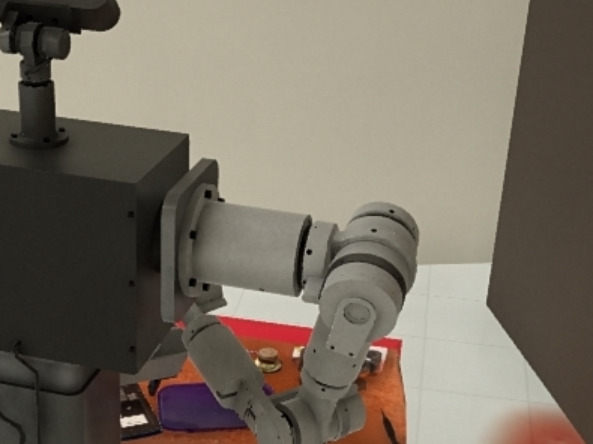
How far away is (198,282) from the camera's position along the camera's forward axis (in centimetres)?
123.8

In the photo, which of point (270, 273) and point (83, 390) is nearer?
point (270, 273)

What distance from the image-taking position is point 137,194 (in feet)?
3.745

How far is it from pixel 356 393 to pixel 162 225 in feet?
1.453

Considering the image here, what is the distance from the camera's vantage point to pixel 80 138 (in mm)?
1252

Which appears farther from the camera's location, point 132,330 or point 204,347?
point 204,347

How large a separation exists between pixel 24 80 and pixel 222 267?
299mm

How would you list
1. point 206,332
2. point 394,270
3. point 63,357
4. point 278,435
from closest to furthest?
point 394,270 < point 63,357 < point 278,435 < point 206,332

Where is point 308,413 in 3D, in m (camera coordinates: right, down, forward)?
(0.016, 0.249, 1.413)

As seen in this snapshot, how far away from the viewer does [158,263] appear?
121.4cm

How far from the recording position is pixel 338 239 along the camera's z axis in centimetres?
118.0

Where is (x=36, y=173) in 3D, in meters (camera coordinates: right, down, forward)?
(-0.275, -0.052, 1.153)

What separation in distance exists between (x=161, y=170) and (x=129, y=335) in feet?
0.610

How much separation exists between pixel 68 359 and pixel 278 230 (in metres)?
0.287

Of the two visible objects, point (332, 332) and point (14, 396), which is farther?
point (14, 396)

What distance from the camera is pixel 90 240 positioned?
45.98 inches

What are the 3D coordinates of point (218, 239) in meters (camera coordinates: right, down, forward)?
(-0.085, 0.019, 1.187)

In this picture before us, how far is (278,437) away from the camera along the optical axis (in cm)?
138.7

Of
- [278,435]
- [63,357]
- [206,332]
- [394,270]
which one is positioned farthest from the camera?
[206,332]

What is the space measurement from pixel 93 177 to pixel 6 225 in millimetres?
124

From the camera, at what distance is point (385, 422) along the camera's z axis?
179.6 cm

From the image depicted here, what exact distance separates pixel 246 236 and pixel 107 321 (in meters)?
0.183

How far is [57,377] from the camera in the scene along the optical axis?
1.283 metres
